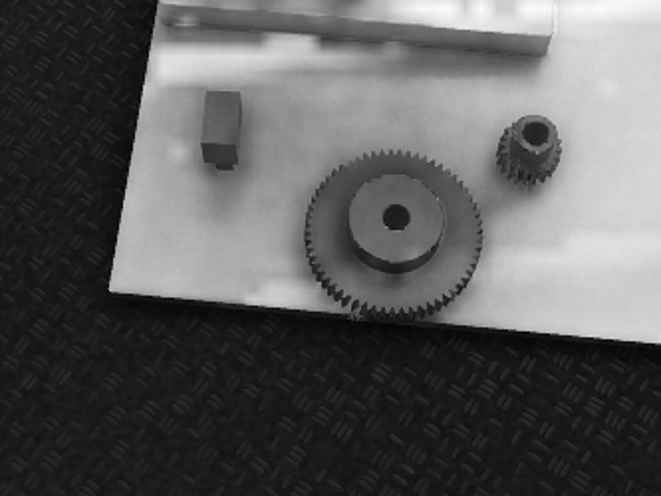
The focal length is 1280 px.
Prompt: What distance separates the small grey block near (x=227, y=127) from the large grey round gear near (x=368, y=215)? Measure in cm.
Response: 5.8

Prompt: Looking at this photo, what's the depth of the small grey gear near (x=519, y=157)? Measure in cm.
Response: 45.8

Prompt: Quick one: depth of the small grey block near (x=227, y=127)? Measure in cm.
Response: 44.6

Prompt: What distance is the large grey round gear near (x=368, y=215) from the camera at? Measure in cm.
Response: 44.1

Prompt: what depth is the spot at pixel (x=22, y=344) at
Measure in cm.
Response: 44.9

